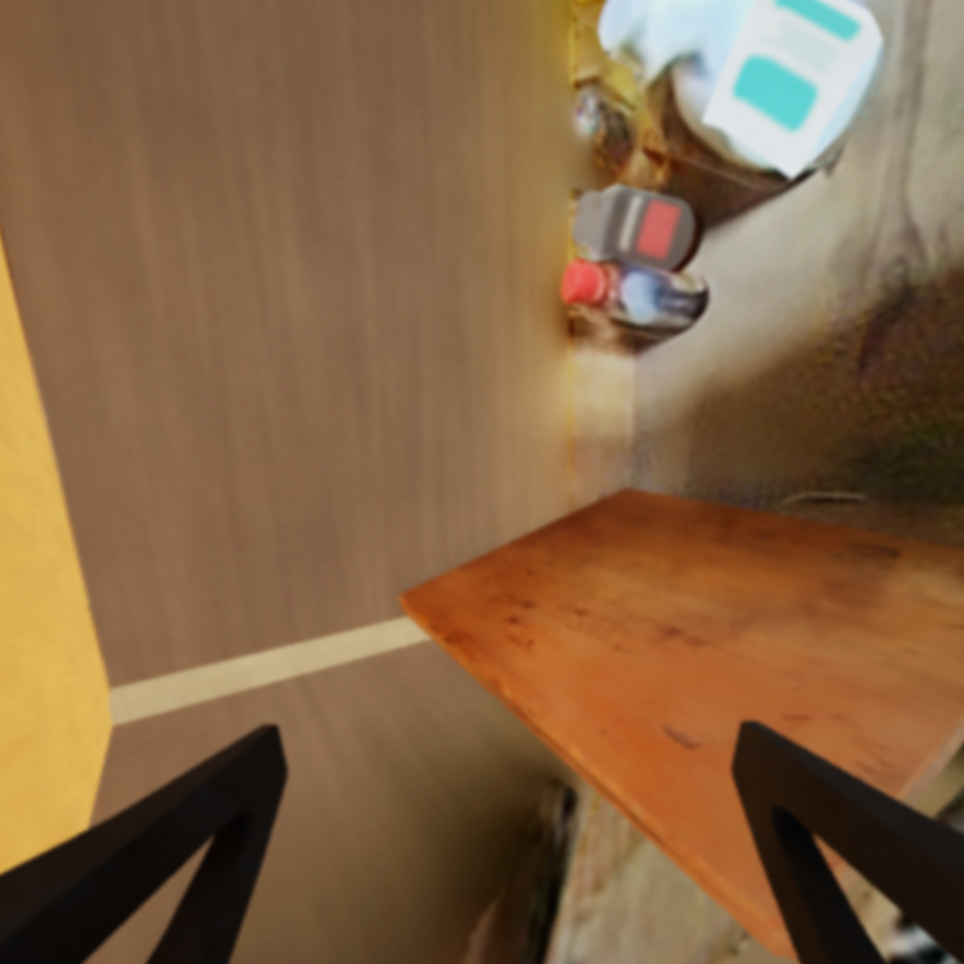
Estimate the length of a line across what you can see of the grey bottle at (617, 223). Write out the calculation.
True size ≈ 12.9 cm
Opposite edges: (574, 215), (692, 237)
Size in the image = √((692 - 574)² + (237 - 215)²) = 120 px
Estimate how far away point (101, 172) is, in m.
0.346
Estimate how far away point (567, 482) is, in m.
0.614
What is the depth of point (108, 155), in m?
0.346
